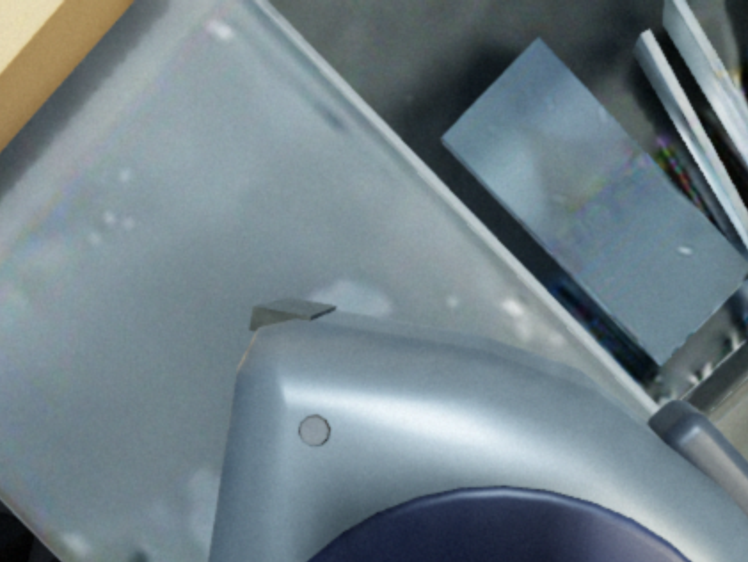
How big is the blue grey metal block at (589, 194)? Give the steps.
Actual size ≈ 13.4 cm
Opposite edges: (487, 87), (708, 317)
Size in pixels = sqrt((708 - 487)^2 + (317 - 87)^2) = 319 px
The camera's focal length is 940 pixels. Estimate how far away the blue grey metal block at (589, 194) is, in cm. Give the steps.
Distance = focal length * actual size / size in pixels = 940 * 13.4 / 319 = 39.5 cm
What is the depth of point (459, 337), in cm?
10.4
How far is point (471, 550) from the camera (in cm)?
8.5
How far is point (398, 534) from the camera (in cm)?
8.5
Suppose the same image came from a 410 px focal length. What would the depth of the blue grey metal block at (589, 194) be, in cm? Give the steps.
Distance = focal length * actual size / size in pixels = 410 * 13.4 / 319 = 17.2 cm
